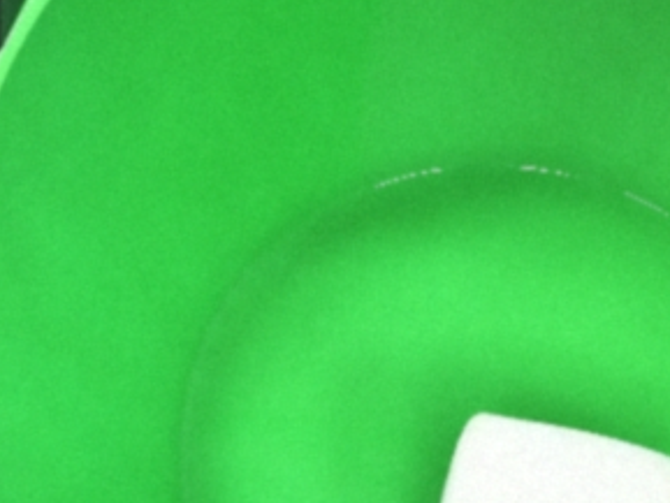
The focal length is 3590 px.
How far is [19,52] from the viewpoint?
439 millimetres

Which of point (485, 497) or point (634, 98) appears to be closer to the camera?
point (485, 497)

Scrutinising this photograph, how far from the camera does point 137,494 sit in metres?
0.48

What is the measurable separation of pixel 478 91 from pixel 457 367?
39 millimetres

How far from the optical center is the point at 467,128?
504mm

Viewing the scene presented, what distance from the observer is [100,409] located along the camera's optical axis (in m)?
0.47

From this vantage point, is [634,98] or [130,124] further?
[634,98]

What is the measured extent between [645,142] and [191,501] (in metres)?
0.08

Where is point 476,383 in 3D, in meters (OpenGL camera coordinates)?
(0.019, -0.018, -0.497)

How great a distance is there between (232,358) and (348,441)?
0.065ft

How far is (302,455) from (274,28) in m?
0.06

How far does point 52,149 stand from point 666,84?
93 millimetres

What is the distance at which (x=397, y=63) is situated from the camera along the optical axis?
1.626ft

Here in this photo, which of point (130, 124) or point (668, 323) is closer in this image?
point (130, 124)

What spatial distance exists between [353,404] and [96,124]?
0.06 metres

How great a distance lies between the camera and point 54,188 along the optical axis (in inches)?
18.04

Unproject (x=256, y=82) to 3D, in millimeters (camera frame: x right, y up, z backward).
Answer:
(-11, 23, -486)

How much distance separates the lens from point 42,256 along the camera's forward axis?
1.502ft

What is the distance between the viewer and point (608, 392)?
1.634 ft

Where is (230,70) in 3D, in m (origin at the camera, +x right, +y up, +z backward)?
(-0.014, 0.024, -0.481)

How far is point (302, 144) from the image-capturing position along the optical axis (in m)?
0.50
